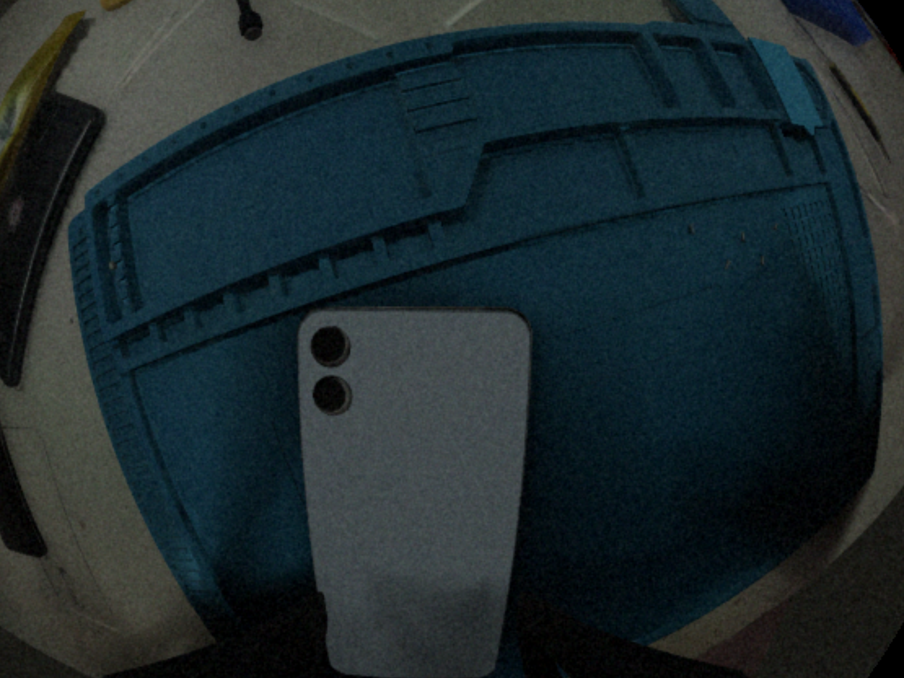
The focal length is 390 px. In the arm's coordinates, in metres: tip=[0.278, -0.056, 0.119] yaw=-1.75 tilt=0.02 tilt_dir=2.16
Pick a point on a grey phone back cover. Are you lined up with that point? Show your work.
Grey phone back cover: at (434, 558)
Going straight down, the gripper lands at: (422, 562)
Offset right in the image ~ 0.004 m
Offset up in the image ~ 0.002 m
Image right, in the arm's axes = (cos(yaw), sin(yaw)) = (cos(-1.75), sin(-1.75)) = (-0.178, -0.984)
Image up, in the arm's axes = (-sin(yaw), cos(yaw)) = (0.984, -0.178)
Move = offset right * image right + offset up * image up = 0.004 * (-0.178, -0.984) + 0.002 * (0.984, -0.178) = (0.001, -0.004) m
Target = tip + move = (0.278, -0.056) + (0.001, -0.004) = (0.279, -0.060) m
Length of the move = sqrt(0.001**2 + (-0.004)**2) = 0.004 m
Lined up (within 0.02 m)? 0.004 < 0.02, so yes
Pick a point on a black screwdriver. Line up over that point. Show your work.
Black screwdriver: at (248, 17)
Going straight down, the gripper lands at: (422, 562)
Offset right in the image ~ -0.073 m
Offset up in the image ~ 0.220 m
Image right, in the arm's axes = (cos(yaw), sin(yaw)) = (cos(-1.75), sin(-1.75)) = (-0.178, -0.984)
Image up, in the arm's axes = (-sin(yaw), cos(yaw)) = (0.984, -0.178)
Move = offset right * image right + offset up * image up = -0.073 * (-0.178, -0.984) + 0.220 * (0.984, -0.178) = (0.229, 0.033) m
Target = tip + move = (0.278, -0.056) + (0.229, 0.033) = (0.507, -0.023) m
Length of the move = sqrt(0.229**2 + 0.033**2) = 0.231 m
Lined up before moving (within 0.02 m)? 0.231 >= 0.02, so no
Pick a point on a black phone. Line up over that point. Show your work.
Black phone: at (2, 320)
Going straight down, the gripper lands at: (422, 562)
Offset right in the image ~ -0.236 m
Offset up in the image ~ 0.093 m
Image right, in the arm's axes = (cos(yaw), sin(yaw)) = (cos(-1.75), sin(-1.75)) = (-0.178, -0.984)
Image up, in the arm's axes = (-sin(yaw), cos(yaw)) = (0.984, -0.178)
Move = offset right * image right + offset up * image up = -0.236 * (-0.178, -0.984) + 0.093 * (0.984, -0.178) = (0.134, 0.216) m
Target = tip + move = (0.278, -0.056) + (0.134, 0.216) = (0.412, 0.160) m
Length of the move = sqrt(0.134**2 + 0.216**2) = 0.254 m
Lined up before moving (within 0.02 m)? 0.254 >= 0.02, so no
